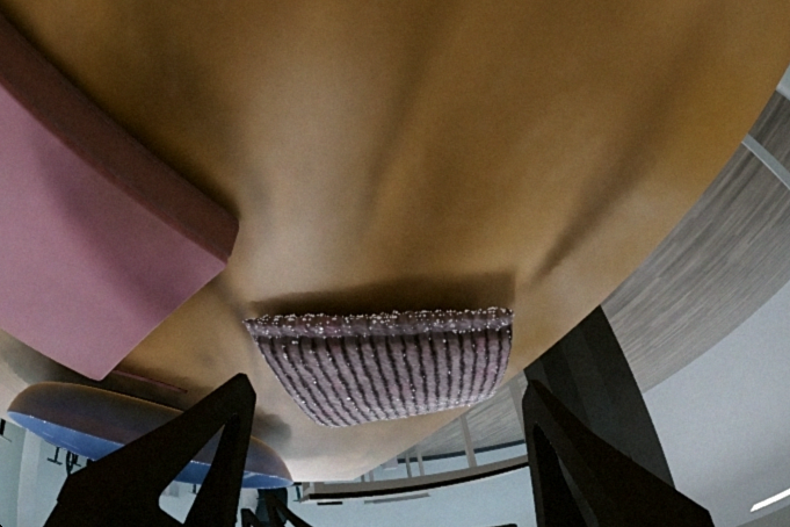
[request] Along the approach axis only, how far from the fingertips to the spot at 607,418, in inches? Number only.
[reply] 5.1
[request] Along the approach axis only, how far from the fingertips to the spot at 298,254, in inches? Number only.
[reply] 0.2
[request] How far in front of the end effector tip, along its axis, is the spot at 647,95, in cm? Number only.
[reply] 0.6
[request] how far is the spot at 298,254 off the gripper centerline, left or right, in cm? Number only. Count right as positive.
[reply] -2.1
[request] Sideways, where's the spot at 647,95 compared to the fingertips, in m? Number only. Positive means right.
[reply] +0.070
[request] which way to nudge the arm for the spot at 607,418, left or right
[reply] right
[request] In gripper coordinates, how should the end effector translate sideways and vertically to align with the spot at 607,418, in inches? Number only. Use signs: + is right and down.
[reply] +9.8, +10.1
